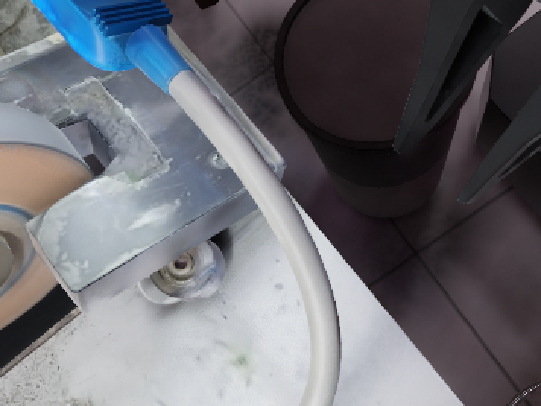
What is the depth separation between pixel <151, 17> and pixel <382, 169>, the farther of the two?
around 69.4 cm

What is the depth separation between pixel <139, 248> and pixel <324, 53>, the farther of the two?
around 58.1 cm

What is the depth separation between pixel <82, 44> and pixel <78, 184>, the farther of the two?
around 7.8 cm

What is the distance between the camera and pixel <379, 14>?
around 82.8 cm

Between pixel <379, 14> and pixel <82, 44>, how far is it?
around 69.4 cm

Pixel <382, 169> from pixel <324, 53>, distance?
around 17.4 cm

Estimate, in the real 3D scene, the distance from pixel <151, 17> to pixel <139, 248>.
around 9.3 cm

